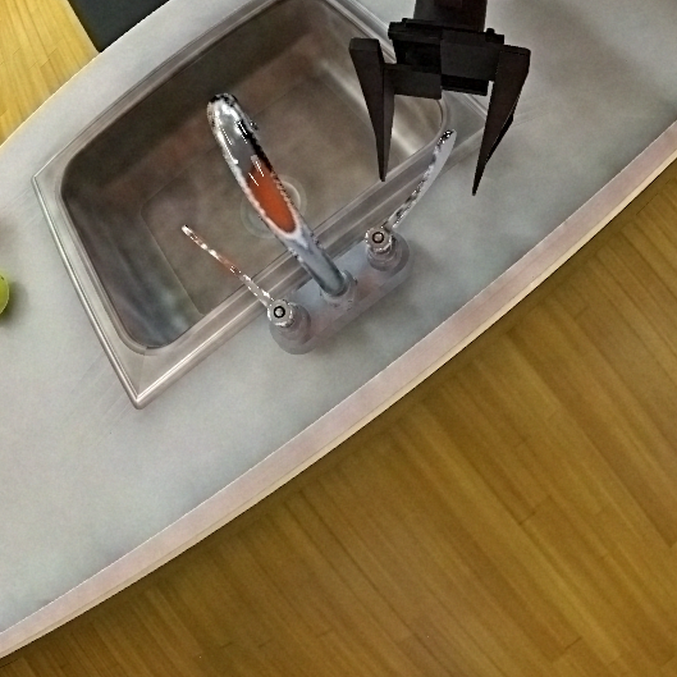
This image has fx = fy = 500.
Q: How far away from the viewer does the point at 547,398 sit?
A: About 1224 mm.
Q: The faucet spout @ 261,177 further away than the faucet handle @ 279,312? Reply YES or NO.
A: NO
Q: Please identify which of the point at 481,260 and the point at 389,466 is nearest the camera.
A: The point at 481,260 is closest.
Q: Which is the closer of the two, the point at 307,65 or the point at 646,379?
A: I'd say the point at 307,65.
